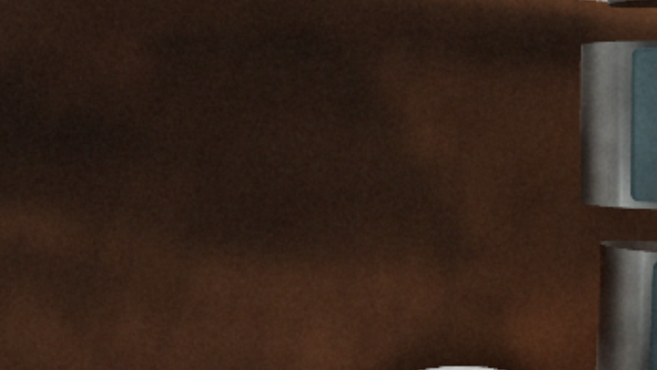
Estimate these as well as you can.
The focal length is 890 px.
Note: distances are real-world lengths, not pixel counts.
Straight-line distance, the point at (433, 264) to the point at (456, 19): 7.9 cm.
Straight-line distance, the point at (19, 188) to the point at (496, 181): 12.2 cm.
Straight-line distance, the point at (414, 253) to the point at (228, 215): 4.7 cm.
